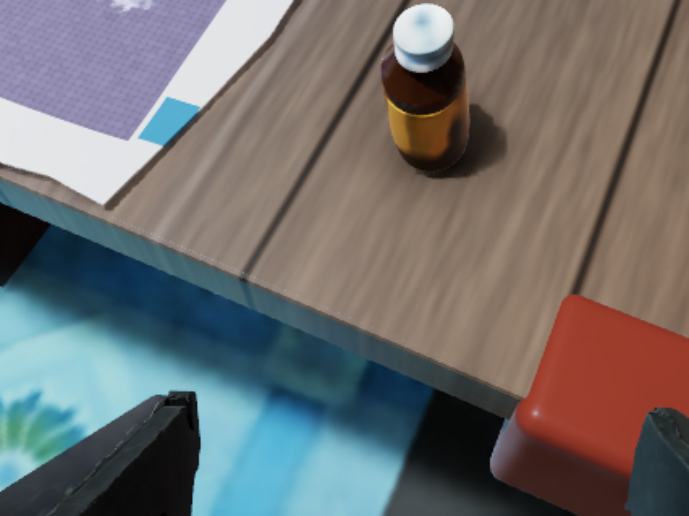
(1) I want to know how far the amber bottle seen at 422,118 is from the camera.
Solution: 23.3 cm
(2) Please report the left/right offset of pixel 88,78 from the gripper.
Solution: 11.4 cm left
(3) How much lateral travel brings the tool tip in line with pixel 15,29?
Solution: 14.3 cm left
(4) Work out how far the gripper fingertips are from pixel 12,105.
Solution: 21.9 cm
